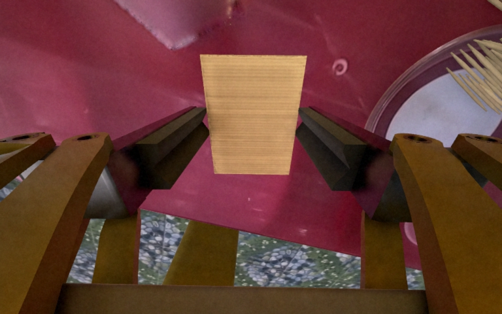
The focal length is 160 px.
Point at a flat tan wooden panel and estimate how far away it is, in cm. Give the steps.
Position in the image: (236, 89)
Edge pixels: (252, 173), (253, 55)
Size in pixels = √((253 - 252)² + (173 - 55)²) = 118 px
True size ≈ 8.6 cm
Distance from the camera = focal length · true size / size in pixels = 160 · 8.6 / 118 = 11.7 cm
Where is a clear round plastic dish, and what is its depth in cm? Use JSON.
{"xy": [404, 108], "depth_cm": 14.0}
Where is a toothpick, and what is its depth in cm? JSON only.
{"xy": [470, 72], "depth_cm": 12.5}
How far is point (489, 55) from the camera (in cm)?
11.9
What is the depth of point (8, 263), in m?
0.016
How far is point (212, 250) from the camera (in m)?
0.431
